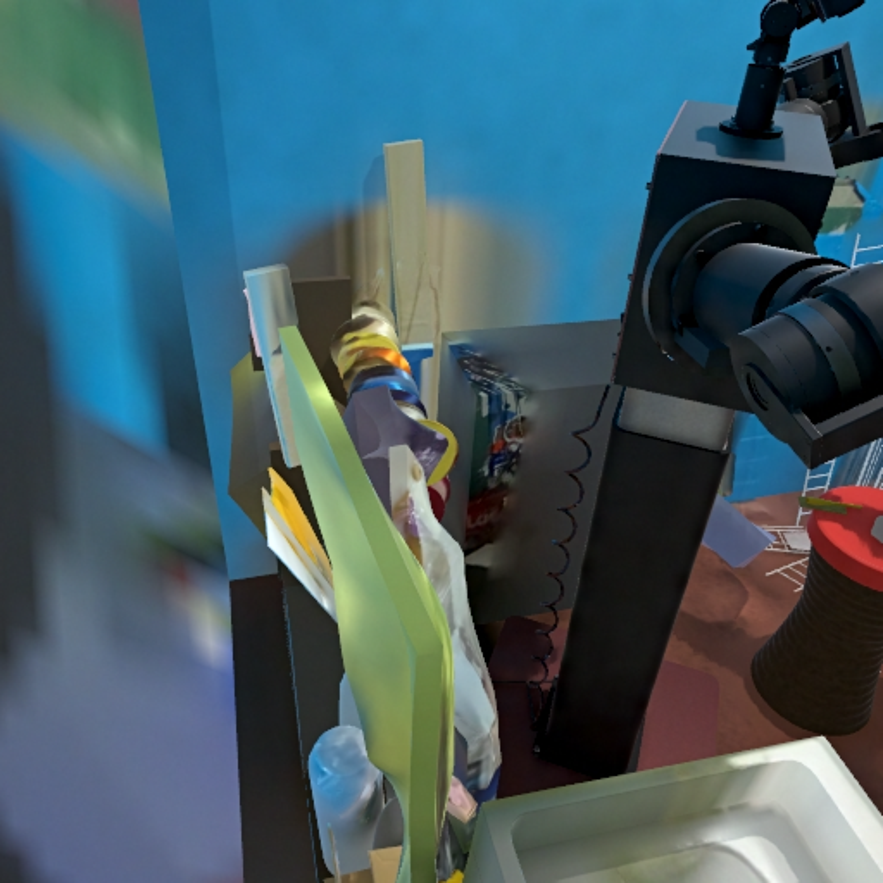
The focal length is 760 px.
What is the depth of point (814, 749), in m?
0.430
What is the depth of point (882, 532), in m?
1.362
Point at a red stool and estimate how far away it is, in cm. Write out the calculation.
Location: (820, 654)
Edge pixels: (802, 729), (854, 486)
Size in pixels = √((854 − 802)² + (729 − 486)²) = 249 px
True size ≈ 51.0 cm
Distance from the camera = focal length × true size / size in pixels = 760 × 51.0 / 249 = 155.7 cm
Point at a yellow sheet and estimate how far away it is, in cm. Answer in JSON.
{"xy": [294, 516], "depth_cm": 95.9}
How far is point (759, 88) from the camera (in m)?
0.809
